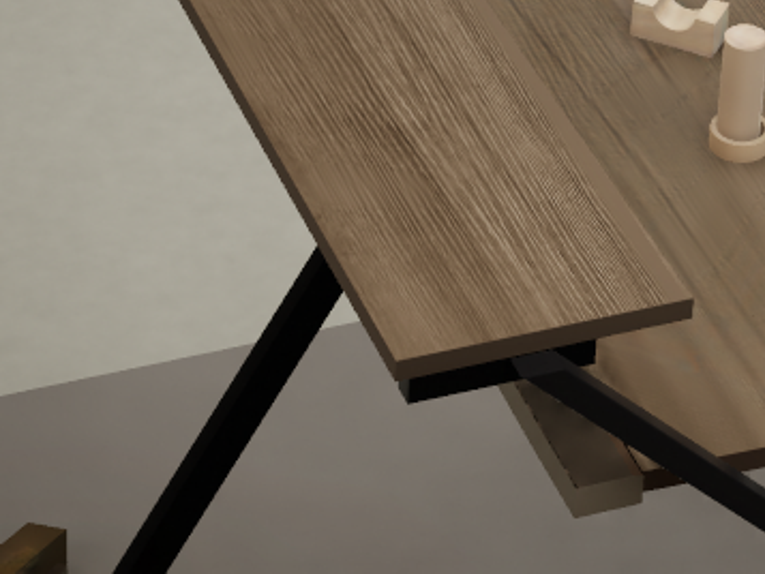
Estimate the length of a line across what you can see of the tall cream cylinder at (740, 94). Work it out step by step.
True span: about 8.2 cm
Edge pixels: (737, 141), (747, 23)
Span in the image = sqrt((747 - 737)^2 + (141 - 23)^2) = 118 px
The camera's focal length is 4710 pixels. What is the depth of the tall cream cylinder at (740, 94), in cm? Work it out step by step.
Distance from the camera = focal length * true span / span in the image = 4710 * 8.2 / 118 = 327.3 cm
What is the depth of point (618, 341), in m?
3.00
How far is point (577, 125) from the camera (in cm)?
318.6
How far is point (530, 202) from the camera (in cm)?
289.5
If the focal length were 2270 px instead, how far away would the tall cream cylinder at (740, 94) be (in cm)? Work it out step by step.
Distance from the camera = focal length * true span / span in the image = 2270 * 8.2 / 118 = 157.7 cm
